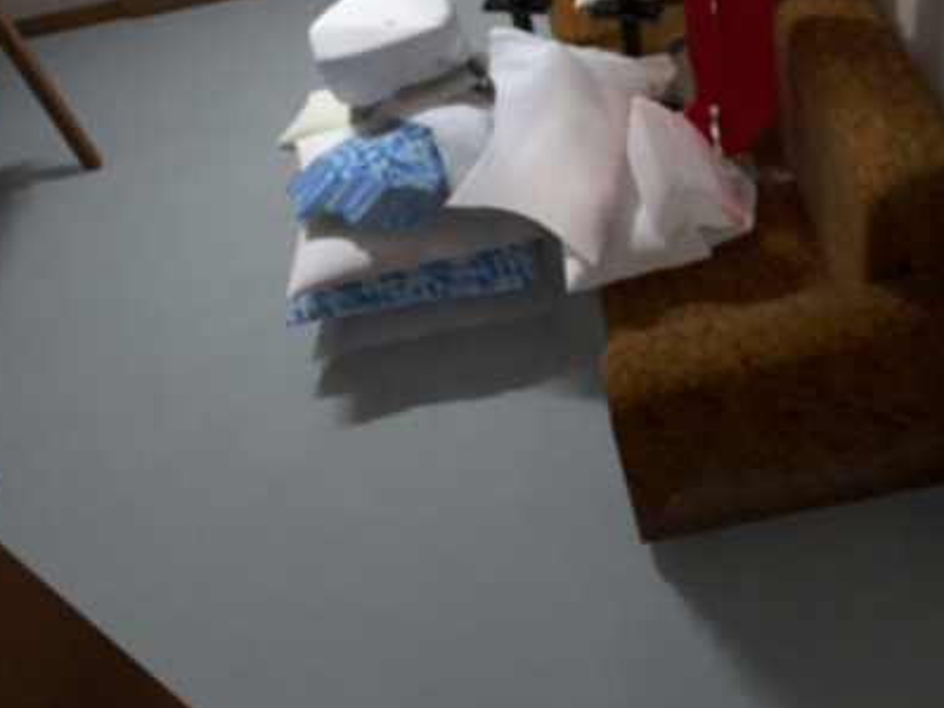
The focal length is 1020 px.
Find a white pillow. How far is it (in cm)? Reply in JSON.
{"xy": [552, 150], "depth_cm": 238.1}
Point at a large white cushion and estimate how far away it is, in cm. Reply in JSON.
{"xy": [391, 53], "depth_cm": 257.0}
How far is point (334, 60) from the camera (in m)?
2.577
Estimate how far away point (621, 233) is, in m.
2.336
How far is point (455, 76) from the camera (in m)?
2.807
